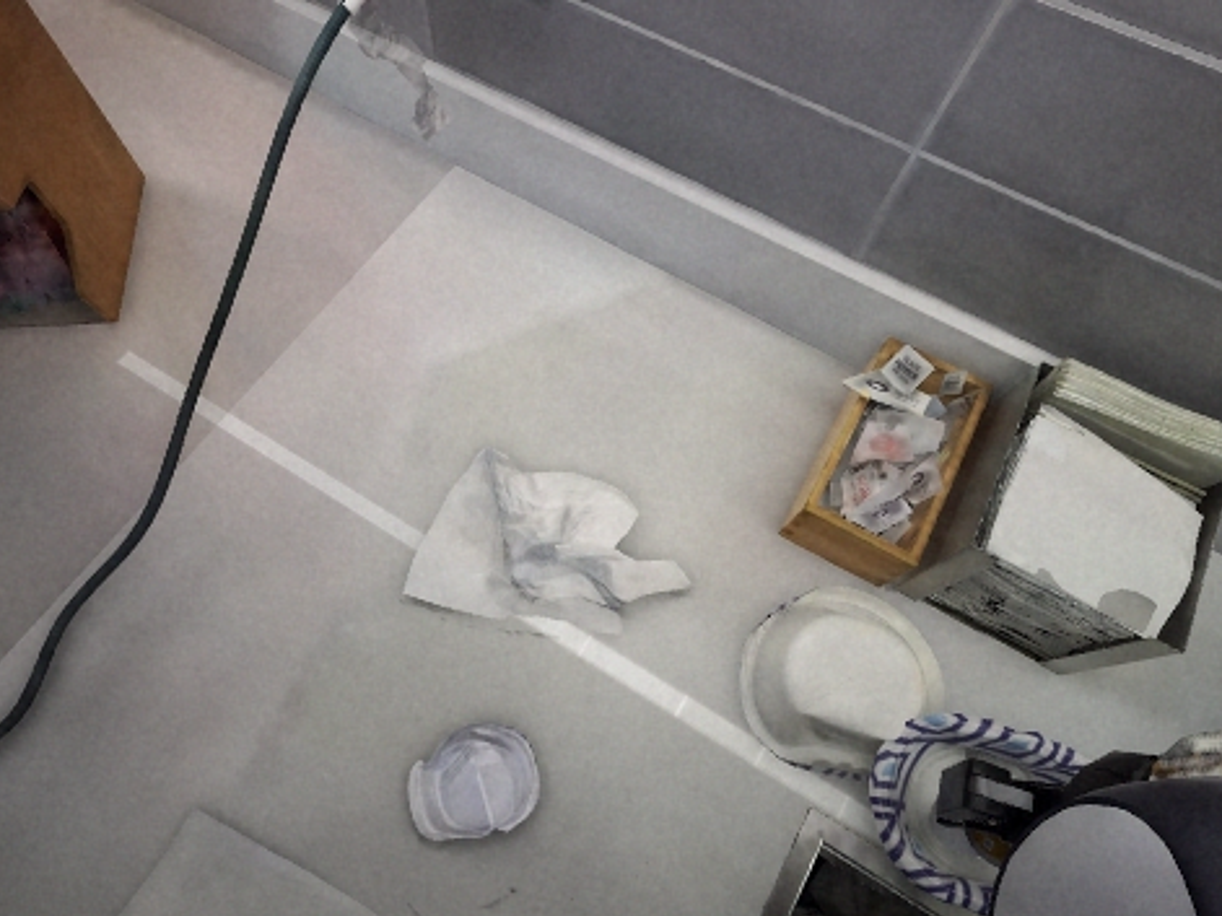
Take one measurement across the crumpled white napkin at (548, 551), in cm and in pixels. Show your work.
True size ≈ 19.8 cm
Edges: (436, 517), (671, 589)
Size in the image = √((671 − 436)² + (589 − 517)²) = 246 px
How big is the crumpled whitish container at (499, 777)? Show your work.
True size ≈ 9.3 cm
Edges: (407, 785), (539, 776)
Size in the image = √((539 − 407)² + (785 − 776)²) = 132 px
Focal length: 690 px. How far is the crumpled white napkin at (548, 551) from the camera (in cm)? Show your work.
Distance = focal length × true size / size in the image = 690 × 19.8 / 246 = 55.5 cm
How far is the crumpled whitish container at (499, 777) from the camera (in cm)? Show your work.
Distance = focal length × true size / size in the image = 690 × 9.3 / 132 = 48.6 cm
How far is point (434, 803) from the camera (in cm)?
48.8
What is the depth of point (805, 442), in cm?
60.1
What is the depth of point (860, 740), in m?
0.49
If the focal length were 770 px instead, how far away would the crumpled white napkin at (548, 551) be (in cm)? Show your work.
Distance = focal length × true size / size in the image = 770 × 19.8 / 246 = 62.0 cm
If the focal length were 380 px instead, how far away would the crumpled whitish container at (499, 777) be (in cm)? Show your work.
Distance = focal length × true size / size in the image = 380 × 9.3 / 132 = 26.8 cm
